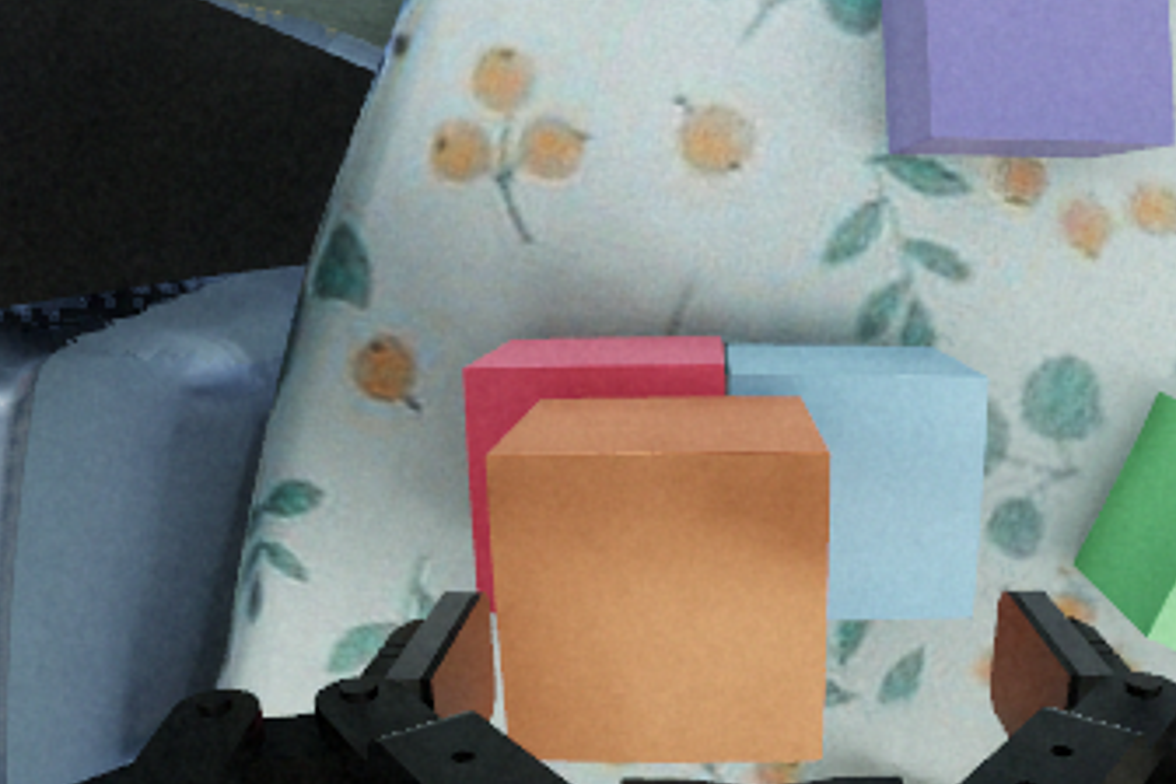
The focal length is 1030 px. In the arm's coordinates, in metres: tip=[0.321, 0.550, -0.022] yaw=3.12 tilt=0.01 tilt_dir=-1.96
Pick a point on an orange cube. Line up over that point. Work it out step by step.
Orange cube: pixel (719, 649)
Where the gripper would land: (739, 566)
Error right in the picture ≈ -0.005 m
Error up in the picture ≈ -0.019 m
Picture right, in the arm's axes = (cos(yaw), sin(yaw)) = (cos(3.12), sin(3.12)) = (-1.000, 0.022)
Picture up, in the arm's axes = (-sin(yaw), cos(yaw)) = (-0.022, -1.000)
Move = error right × picture right + error up × picture up = -0.005 × (-1.000, 0.022) + (-0.019) × (-0.022, -1.000) = (0.005, 0.019) m
Goal = tip + move = (0.321, 0.550) + (0.005, 0.019) = (0.326, 0.569) m
Distance to move = √(0.005² + 0.019²) = 0.01965 m
Lined up before the move (within 0.02 m)? 0.01965 < 0.02, so yes
